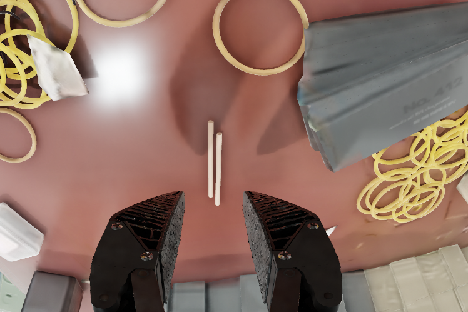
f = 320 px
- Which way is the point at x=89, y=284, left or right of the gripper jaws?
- left
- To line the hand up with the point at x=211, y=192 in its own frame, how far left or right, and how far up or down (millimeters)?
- 1 mm to the left, then 11 mm down
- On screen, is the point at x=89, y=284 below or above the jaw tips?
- below
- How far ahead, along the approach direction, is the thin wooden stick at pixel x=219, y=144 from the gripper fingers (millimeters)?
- 14 mm
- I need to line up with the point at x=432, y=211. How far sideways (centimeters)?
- 19.6 cm to the right
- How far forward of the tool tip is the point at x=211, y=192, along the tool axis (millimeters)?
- 28 mm
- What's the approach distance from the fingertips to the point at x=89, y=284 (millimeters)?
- 85 mm
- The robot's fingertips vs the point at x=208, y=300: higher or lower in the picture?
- higher
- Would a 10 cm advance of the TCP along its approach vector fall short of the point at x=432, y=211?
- nope
